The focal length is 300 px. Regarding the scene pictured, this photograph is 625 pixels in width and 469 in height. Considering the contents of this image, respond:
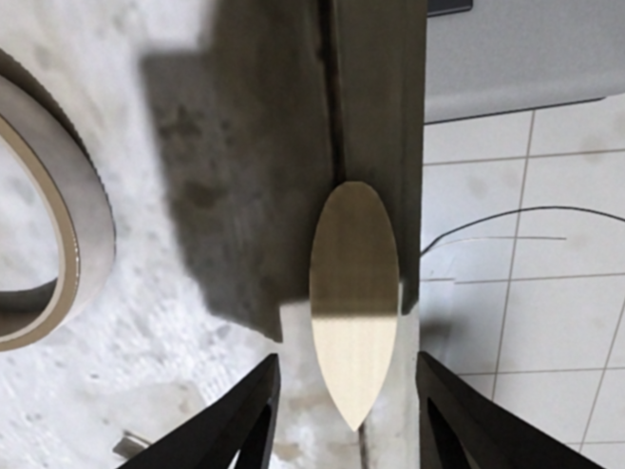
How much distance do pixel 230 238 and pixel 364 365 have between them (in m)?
0.071

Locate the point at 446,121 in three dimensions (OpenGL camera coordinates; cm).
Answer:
(25.8, 20.9, -55.5)

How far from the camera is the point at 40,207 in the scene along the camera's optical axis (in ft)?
0.370

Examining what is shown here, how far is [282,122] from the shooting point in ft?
0.316

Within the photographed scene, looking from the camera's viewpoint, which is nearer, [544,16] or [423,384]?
[423,384]

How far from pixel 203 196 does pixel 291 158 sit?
3.2cm

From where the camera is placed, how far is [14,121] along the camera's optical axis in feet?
0.291

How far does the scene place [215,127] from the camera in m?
0.097

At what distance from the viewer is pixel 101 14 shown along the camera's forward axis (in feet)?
0.299

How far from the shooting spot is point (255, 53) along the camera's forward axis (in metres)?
0.091

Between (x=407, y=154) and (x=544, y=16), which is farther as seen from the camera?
(x=544, y=16)

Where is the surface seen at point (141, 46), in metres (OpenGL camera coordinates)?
(-0.048, 0.053, -0.092)

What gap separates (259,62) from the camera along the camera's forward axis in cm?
9.1

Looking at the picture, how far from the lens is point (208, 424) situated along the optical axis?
65mm

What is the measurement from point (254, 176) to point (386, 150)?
0.045m

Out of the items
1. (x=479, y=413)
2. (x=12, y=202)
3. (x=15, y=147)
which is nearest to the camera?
(x=479, y=413)

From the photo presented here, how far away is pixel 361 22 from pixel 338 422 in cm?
15.7

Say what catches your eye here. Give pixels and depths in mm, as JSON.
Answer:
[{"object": "tape roll", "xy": [85, 268], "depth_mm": 102}]
